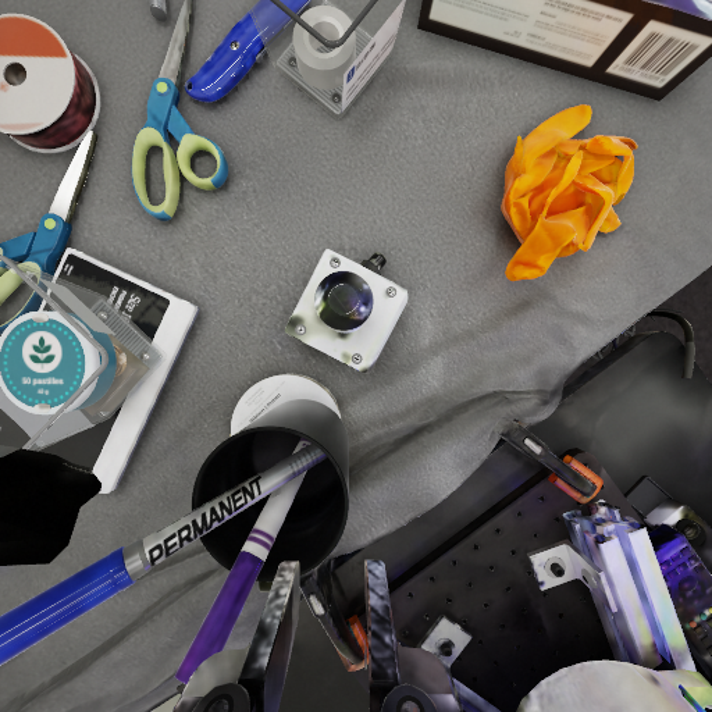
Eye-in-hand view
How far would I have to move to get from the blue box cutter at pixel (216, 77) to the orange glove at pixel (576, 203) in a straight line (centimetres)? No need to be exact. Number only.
33
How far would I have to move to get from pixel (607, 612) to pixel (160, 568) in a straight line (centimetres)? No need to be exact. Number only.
41
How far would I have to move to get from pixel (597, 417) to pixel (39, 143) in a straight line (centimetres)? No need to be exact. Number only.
58
